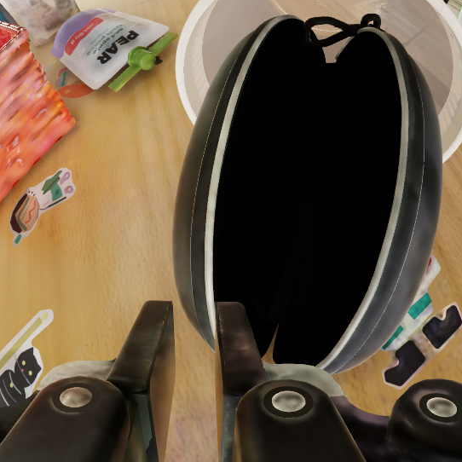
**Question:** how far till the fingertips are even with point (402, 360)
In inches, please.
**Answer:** Approx. 1.4 in.

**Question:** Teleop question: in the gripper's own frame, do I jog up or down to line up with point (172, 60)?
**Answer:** Up.

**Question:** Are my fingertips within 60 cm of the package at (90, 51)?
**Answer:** Yes.

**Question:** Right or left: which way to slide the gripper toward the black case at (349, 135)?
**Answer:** Right.

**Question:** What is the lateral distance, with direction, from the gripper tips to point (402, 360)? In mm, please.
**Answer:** Right by 89 mm.

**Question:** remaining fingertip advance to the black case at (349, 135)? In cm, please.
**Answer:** Approx. 5.8 cm.

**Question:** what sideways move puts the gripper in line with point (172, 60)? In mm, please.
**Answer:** Left by 22 mm.

